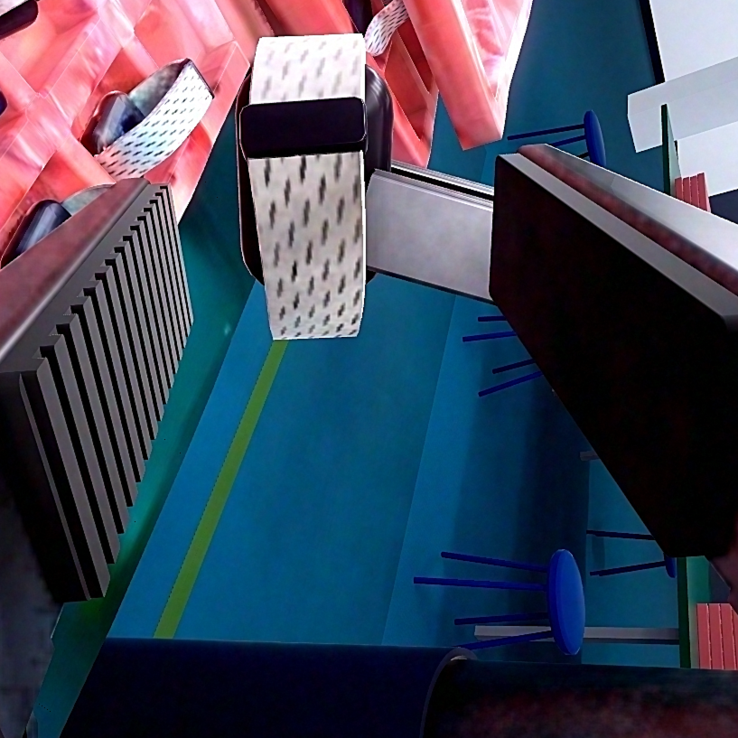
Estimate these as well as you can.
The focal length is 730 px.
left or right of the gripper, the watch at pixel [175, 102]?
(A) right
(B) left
B
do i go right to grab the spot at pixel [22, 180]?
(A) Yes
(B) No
B
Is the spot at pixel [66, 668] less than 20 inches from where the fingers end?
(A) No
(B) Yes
B
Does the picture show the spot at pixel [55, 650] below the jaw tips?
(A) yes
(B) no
A
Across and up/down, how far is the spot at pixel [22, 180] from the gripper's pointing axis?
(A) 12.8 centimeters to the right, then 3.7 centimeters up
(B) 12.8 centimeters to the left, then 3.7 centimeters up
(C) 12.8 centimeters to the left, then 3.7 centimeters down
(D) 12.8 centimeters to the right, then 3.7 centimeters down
C
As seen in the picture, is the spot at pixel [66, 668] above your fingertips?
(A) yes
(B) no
B
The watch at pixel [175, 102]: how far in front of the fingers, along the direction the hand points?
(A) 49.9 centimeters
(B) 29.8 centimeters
B
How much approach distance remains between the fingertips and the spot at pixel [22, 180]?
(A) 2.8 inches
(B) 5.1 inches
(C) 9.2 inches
C
